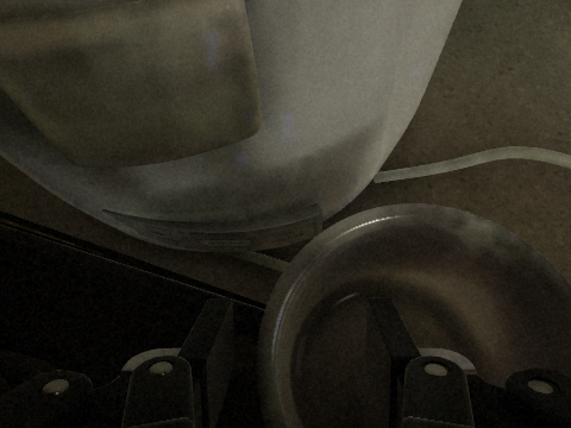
Input: For alignment with point [550, 241], what lateral step should the arm take in inches? Digits only. Count left as positive.
Output: -6.1
Input: For alignment with point [244, 338], what lateral step should the arm take in inches? Digits only. Count left as positive.
Output: +1.1
Input: Along the approach direction, how far must the gripper still advance to reach point [244, 338] in inches? Digits only.
Output: 3.1
Input: how far ahead along the gripper direction is point [550, 241]
[inches] Digits only.
Output: 5.5
